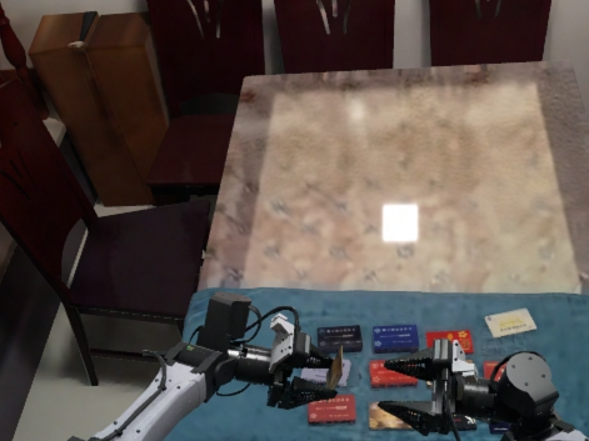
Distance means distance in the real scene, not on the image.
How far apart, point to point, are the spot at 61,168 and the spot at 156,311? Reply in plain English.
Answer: About 0.53 m.
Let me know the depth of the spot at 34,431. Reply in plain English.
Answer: 2.22 m, roughly.
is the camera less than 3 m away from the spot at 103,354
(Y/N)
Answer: Y.
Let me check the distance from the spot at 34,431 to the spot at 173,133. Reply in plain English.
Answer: Best guess: 1.13 m.
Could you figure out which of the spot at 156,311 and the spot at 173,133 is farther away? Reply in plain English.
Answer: The spot at 173,133, I'd say.
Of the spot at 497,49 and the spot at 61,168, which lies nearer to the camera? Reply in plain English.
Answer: The spot at 61,168 is nearer the lens.
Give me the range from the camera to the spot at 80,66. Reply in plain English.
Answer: 2.52 m, roughly.
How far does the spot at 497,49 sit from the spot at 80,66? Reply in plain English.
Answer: That's roughly 1.43 m.
